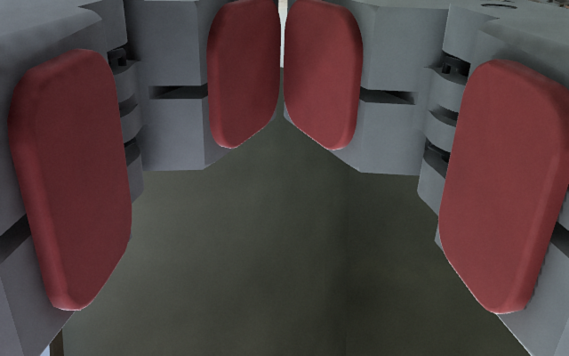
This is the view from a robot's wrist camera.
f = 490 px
Input: Is the spot at <336, 54> further back in the scene than the spot at <551, 25>?
Output: Yep.
Input: Taking 17 cm as the threshold, is the spot at <311, 48> beyond it from the camera?
Output: Nope.
Input: Depth estimate for the spot at <104, 68>, please. Tell me briefly.
Output: Around 6.2 cm.
Input: Which is at less depth: the spot at <135, 14> or the spot at <485, 71>? Tell me briefly.
Output: Should be the spot at <485, 71>.
Input: Work out how far the spot at <106, 197> is from the camera's viewpoint. Answer in a sentence.
Output: Its depth is about 6.5 cm.
